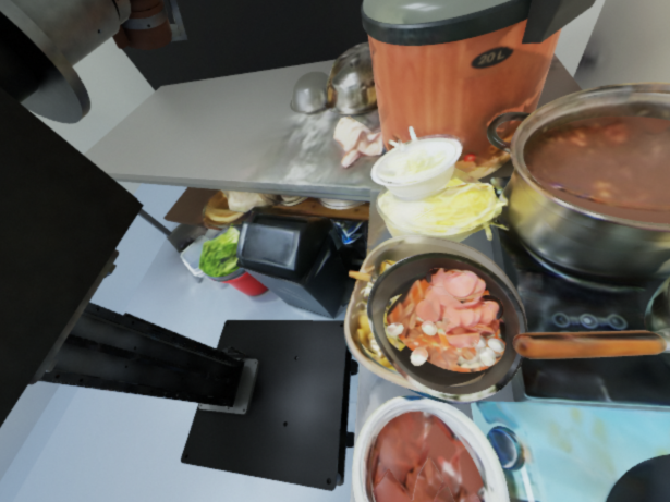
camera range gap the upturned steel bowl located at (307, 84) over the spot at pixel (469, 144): 48.6 cm
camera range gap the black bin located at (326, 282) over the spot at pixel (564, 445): 84.9 cm
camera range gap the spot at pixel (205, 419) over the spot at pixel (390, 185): 41.9 cm
